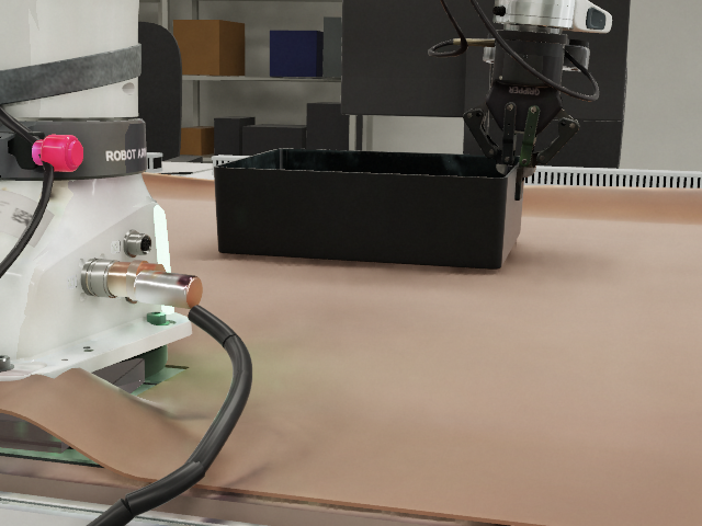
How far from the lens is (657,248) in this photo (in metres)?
1.231

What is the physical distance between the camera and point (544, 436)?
0.568 m

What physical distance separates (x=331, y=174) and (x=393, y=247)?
100 millimetres

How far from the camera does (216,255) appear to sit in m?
1.128

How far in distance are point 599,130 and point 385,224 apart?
2.060 m

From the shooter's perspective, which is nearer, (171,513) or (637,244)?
(171,513)

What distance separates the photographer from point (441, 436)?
0.565 m

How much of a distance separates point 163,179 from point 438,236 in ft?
2.605

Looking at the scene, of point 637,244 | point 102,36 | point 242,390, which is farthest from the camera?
point 637,244

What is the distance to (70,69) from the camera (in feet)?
2.032

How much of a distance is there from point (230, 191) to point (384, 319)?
0.336 m

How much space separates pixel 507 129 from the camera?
1.123 metres

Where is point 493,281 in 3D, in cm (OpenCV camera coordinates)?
(14.0, 1.8, 101.0)

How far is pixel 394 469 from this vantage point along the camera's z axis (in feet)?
1.694

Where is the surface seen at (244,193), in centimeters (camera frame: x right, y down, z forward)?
(-11.6, -7.5, 110.6)

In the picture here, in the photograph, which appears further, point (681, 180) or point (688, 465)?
point (681, 180)

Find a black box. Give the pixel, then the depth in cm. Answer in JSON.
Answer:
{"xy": [444, 202], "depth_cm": 105.3}

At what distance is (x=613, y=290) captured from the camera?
0.972m
